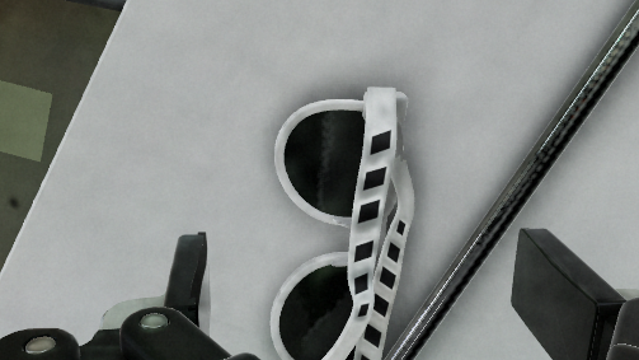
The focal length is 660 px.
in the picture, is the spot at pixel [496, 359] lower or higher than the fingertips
The spot at pixel [496, 359] is lower in the picture.
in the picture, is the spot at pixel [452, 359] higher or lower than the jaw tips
The spot at pixel [452, 359] is lower in the picture.
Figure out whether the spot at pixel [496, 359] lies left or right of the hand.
Confirmed: right.
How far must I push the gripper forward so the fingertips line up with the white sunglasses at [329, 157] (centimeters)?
Estimated 7.5 cm.
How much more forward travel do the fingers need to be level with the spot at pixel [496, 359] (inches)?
3.1 in or so.
